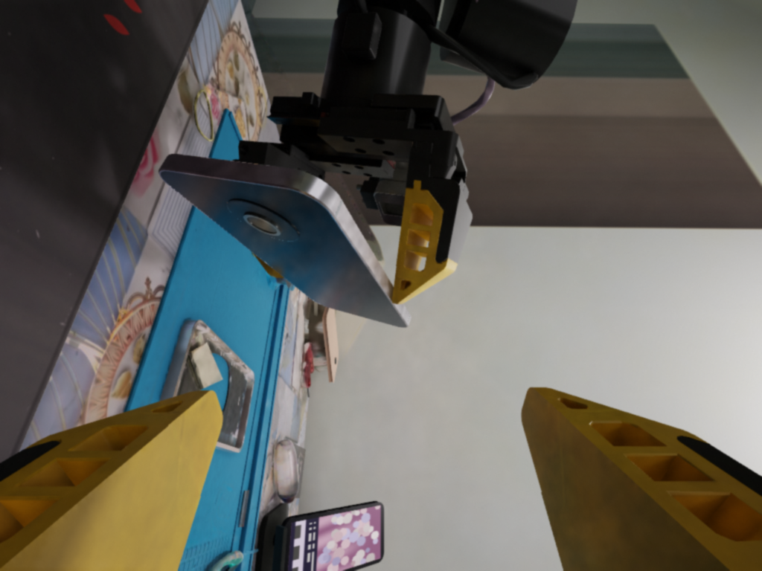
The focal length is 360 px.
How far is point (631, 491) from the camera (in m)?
0.066
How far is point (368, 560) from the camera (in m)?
0.489
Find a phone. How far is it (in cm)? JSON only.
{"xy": [355, 534], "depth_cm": 48.6}
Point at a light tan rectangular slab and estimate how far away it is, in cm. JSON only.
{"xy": [332, 367], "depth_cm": 65.7}
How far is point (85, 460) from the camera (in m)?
0.073
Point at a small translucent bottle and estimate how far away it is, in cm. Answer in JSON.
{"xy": [286, 461], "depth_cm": 49.9}
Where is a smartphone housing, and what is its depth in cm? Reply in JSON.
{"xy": [334, 274], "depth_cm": 18.2}
